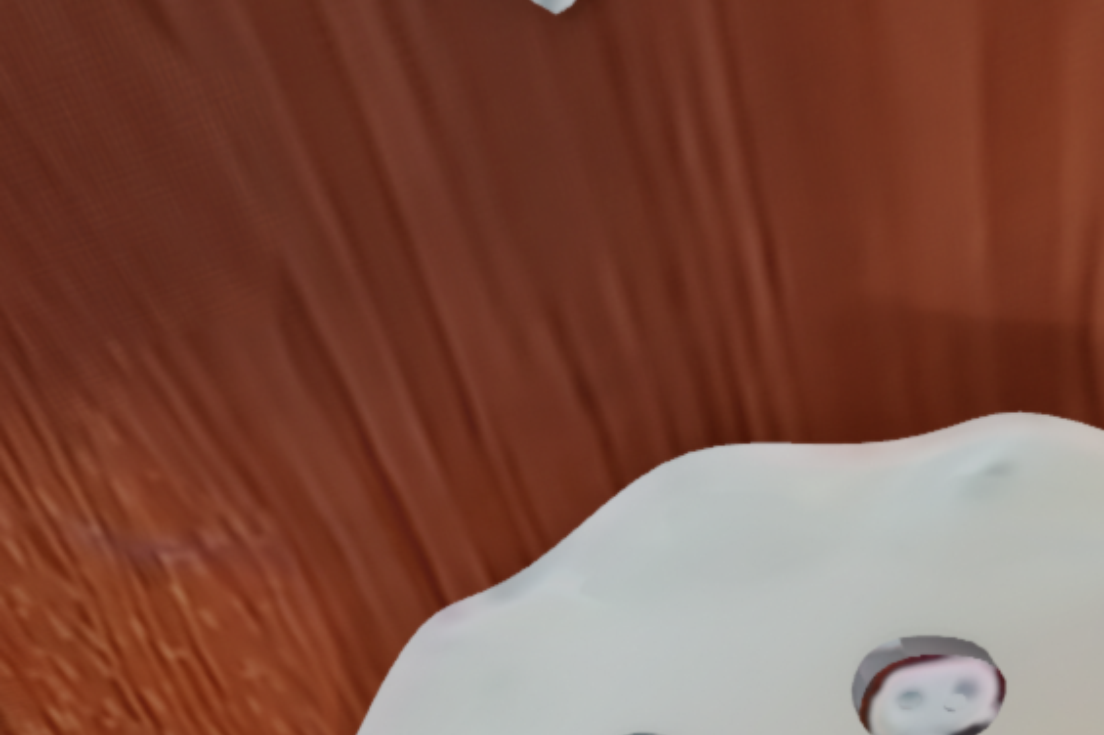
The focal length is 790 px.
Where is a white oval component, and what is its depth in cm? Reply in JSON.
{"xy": [962, 681], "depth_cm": 14.3}
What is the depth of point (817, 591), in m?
0.138
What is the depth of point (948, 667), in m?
0.141
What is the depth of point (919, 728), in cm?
14.7
